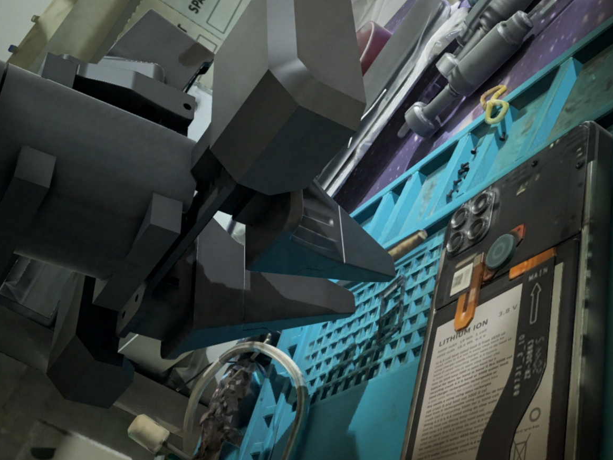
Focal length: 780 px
depth from camera for the open black phone at (526,278)
Answer: Roughly 22.5cm.
What distance separates the sim card tray at (398,284) from the camera?
Answer: 32.0cm, roughly.
Depth of point (366,198) from the viewer?
Answer: Close to 42.9cm.
Which lies at the greater depth: point (487,127) or point (298,243)?
Answer: Point (487,127) is further away.
What depth would a depth sensor at the camera report for point (59,266)?
Answer: Its depth is about 25.6cm.
